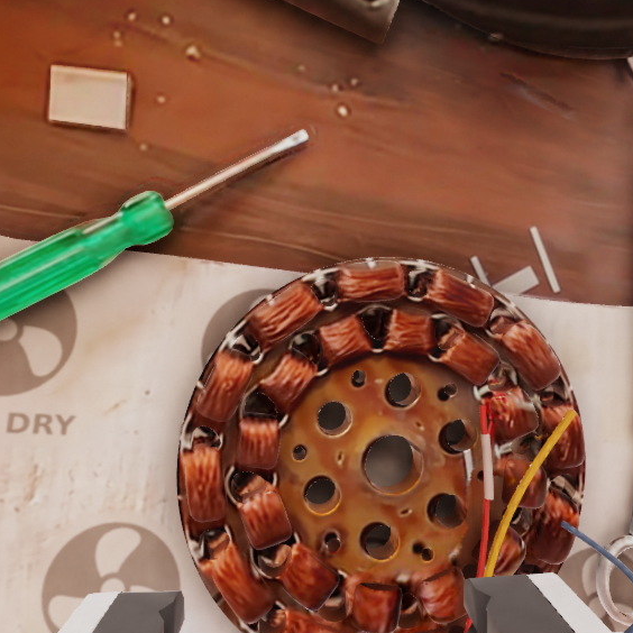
<question>From the wrist camera, does the paper scrap located at 92,102 show up left or right of the gripper?</question>
<answer>left</answer>
<question>Relative to the claw's center line in the wrist camera, how far up or down is the paper scrap located at 92,102? In mm, please. Number only. Count up as positive.</question>
<answer>125</answer>
<question>lateral delta fingertips to the red wire located at 488,496
In mm, please. Number only. Positive means right.</question>
<answer>51</answer>
<question>Would lining up on the yellow wire located at 512,508 mean heading right? (yes/no)</question>
<answer>yes</answer>
<question>How far laterally do the gripper fingers have to travel to be aligned with the spot at pixel 529,58? In mm, please. Number only. Count right as positive.</question>
<answer>83</answer>
<question>Horizontal alignment with the spot at pixel 606,584 requires moving which way, left or right?</question>
<answer>right</answer>
<question>how much further does the gripper need to advance to be level with the paper scrap located at 92,102
In mm, please. Number only.</question>
<answer>77</answer>
<question>What's the remaining forward stroke to the yellow wire located at 512,508? In mm, please. Number only.</question>
<answer>62</answer>
